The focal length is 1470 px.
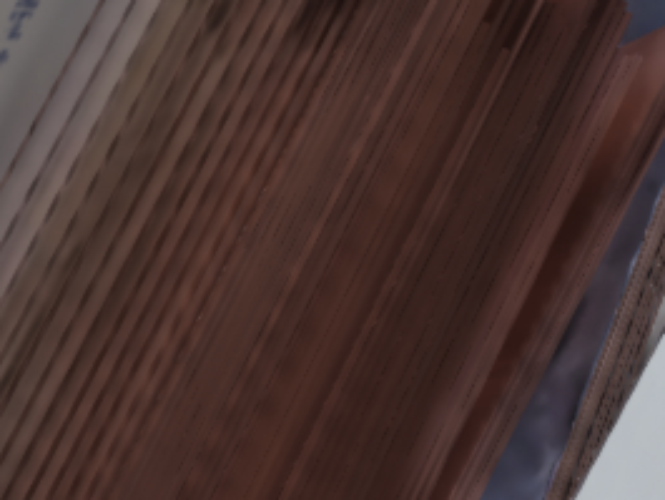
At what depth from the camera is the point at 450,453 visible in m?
0.715

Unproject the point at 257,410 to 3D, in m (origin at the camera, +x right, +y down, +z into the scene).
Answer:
(-0.035, 0.075, 0.688)

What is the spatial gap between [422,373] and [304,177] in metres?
0.113

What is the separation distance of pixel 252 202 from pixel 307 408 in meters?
0.106

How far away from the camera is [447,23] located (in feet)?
2.447

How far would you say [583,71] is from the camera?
2.417 ft

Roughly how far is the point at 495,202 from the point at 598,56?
9.3cm

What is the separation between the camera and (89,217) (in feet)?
2.583

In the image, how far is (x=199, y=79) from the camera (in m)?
0.792

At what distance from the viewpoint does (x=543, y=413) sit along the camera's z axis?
1.331 meters

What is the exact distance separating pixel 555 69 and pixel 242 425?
0.235 metres

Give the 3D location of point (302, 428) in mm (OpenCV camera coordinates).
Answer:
(-14, 83, 685)

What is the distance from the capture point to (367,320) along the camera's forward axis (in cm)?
69.9

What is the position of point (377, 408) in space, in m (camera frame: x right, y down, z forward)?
(0.021, 0.073, 0.688)

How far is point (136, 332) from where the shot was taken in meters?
0.725

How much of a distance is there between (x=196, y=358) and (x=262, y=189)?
0.295 ft

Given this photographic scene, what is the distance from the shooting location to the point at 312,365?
0.694 meters

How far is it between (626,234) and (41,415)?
0.775 meters
